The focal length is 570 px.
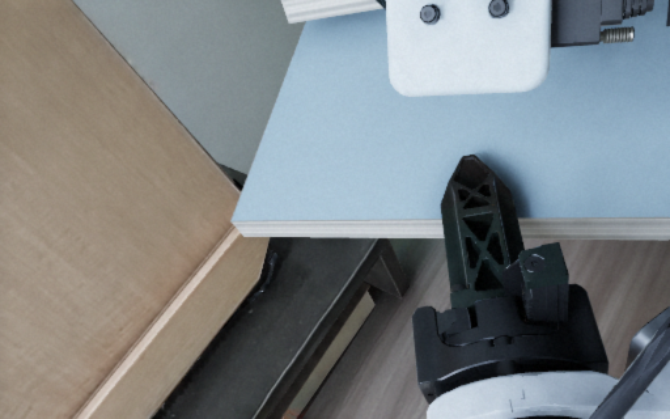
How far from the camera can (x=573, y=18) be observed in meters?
0.170

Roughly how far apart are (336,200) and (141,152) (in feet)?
0.417

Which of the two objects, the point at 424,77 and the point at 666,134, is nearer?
the point at 424,77

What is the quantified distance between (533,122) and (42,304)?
0.863ft

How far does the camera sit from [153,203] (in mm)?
335

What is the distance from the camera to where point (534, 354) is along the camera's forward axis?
18.0 cm

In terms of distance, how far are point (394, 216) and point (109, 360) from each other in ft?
0.631

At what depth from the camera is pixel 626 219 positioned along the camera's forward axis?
22.0 centimetres

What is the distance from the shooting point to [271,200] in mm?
285

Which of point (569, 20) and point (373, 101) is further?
point (373, 101)

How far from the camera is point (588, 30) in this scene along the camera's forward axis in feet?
0.557

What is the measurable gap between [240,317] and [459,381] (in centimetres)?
20.8

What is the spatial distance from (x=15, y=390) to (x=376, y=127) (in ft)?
0.760

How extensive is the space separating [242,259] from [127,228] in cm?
7.3

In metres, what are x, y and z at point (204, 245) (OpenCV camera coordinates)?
(-0.082, 0.023, 0.360)

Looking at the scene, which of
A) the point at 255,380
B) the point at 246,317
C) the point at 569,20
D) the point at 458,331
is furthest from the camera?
the point at 246,317

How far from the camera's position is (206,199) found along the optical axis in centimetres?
35.6

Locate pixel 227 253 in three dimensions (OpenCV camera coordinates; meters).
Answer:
(-0.067, 0.027, 0.357)

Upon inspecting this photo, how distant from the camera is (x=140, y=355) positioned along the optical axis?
12.96 inches

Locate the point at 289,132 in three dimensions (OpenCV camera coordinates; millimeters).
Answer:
(-24, -41, 311)

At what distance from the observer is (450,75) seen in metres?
0.178

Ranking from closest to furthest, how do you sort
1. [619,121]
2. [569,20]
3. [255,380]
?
[569,20] < [619,121] < [255,380]

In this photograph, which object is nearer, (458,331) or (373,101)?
(458,331)
